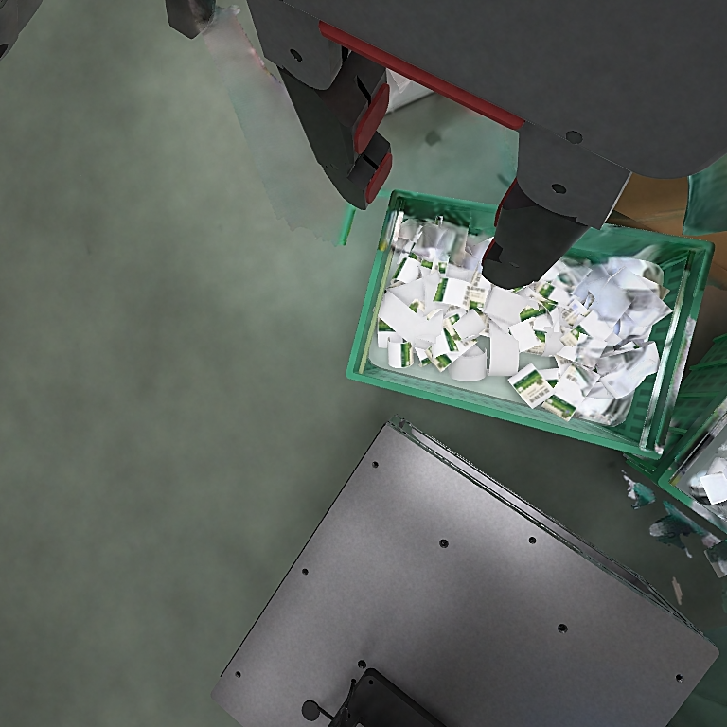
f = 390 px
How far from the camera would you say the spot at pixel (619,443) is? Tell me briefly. I'd say 0.676 metres.
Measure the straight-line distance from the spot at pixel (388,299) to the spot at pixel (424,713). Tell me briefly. approx 0.660 metres
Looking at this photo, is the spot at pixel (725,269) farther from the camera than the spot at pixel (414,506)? Yes.
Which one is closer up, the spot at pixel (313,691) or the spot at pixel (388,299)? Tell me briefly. The spot at pixel (313,691) is closest.
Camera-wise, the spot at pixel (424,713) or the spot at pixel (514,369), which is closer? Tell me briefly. The spot at pixel (424,713).
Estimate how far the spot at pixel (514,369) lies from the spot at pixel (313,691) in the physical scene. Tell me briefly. Approximately 0.616 metres.
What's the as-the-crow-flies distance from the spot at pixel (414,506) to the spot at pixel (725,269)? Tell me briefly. It's about 0.893 metres.
